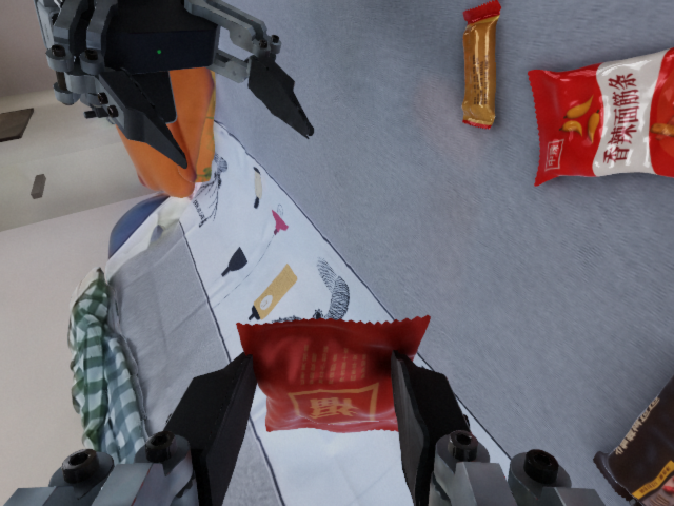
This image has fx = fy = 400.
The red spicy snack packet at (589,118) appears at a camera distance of 19.8 cm.
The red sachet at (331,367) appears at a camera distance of 12.3 cm.
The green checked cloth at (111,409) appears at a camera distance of 77.8 cm.
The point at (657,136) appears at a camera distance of 17.3 cm.
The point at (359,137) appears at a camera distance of 43.2 cm.
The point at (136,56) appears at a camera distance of 22.0 cm.
